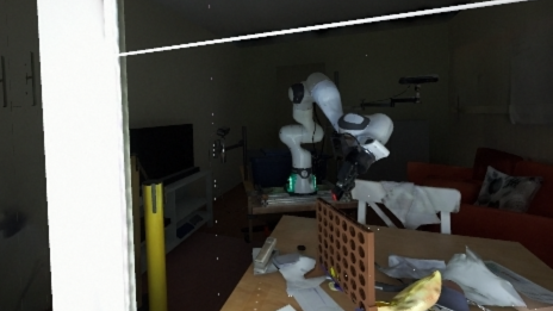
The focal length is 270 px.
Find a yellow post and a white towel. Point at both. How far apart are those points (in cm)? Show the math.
Yellow post: pixel (155, 282), depth: about 95.1 cm
White towel: pixel (401, 204), depth: about 121.2 cm
Gap in the image plane: about 102.5 cm
Depth gap = 121.2 - 95.1 = 26.1 cm
Straight-line distance = sqrt(gap in the image plane^2 + depth gap^2) = sqrt(102.5^2 + 26.1^2) = 105.8 cm
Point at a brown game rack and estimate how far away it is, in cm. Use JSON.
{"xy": [359, 257], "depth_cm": 61.7}
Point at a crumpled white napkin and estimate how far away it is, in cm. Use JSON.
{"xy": [488, 284], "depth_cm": 73.2}
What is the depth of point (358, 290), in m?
0.625
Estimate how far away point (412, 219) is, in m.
1.199
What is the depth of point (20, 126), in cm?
166.3
